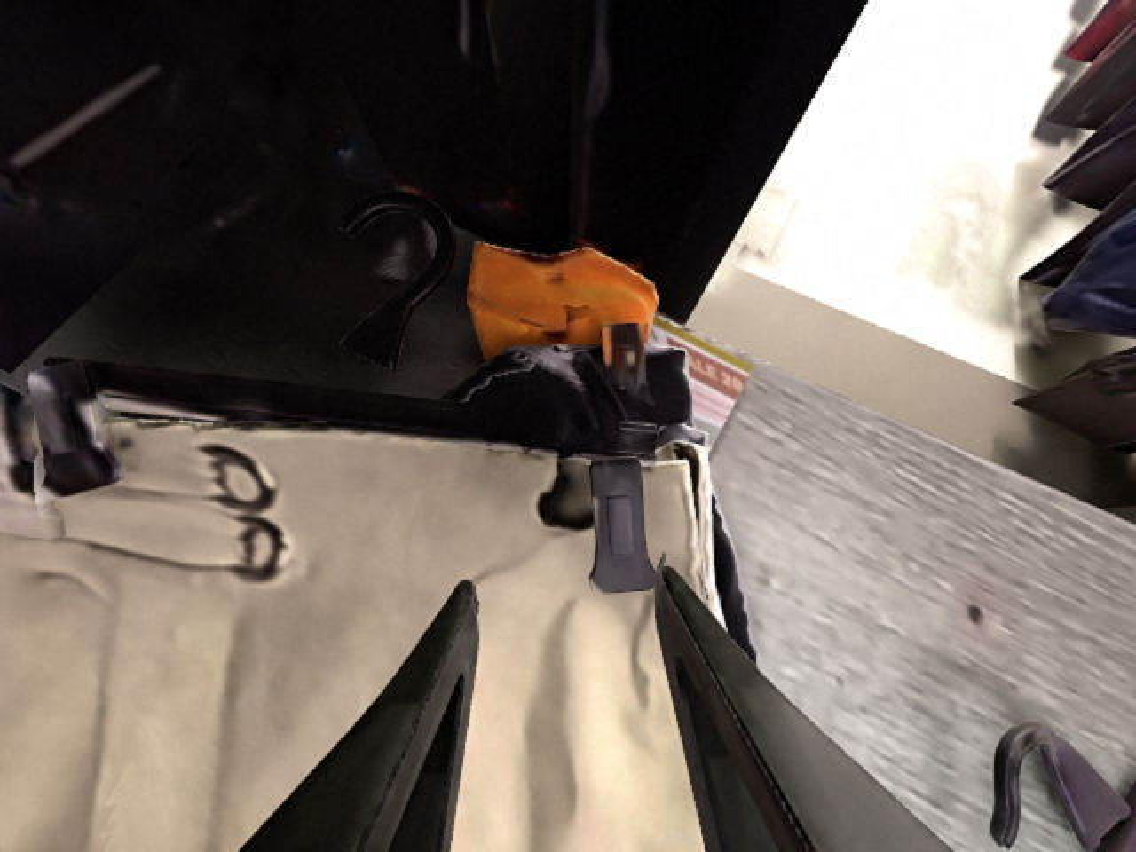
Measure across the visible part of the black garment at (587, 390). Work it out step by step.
True size ≈ 13.3 cm
Edge pixels: (454, 420), (688, 369)
Apparent size = √((688 - 454)² + (420 - 369)²) = 239 px
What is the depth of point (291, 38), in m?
0.475
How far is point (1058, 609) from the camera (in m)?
0.222
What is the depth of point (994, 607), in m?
0.222
